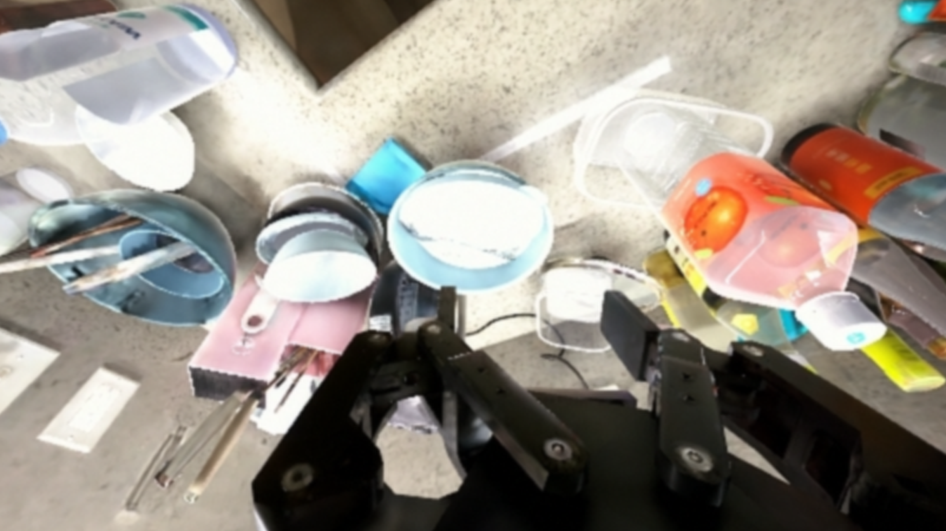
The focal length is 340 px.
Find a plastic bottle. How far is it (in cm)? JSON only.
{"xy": [733, 252], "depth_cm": 25.6}
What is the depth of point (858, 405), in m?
0.083
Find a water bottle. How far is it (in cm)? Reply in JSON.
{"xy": [120, 59], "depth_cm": 26.7}
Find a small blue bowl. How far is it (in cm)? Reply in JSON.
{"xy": [179, 278], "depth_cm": 56.8}
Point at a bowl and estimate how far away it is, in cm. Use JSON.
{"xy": [306, 262], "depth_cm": 52.9}
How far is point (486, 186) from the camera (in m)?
0.371
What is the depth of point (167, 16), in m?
0.325
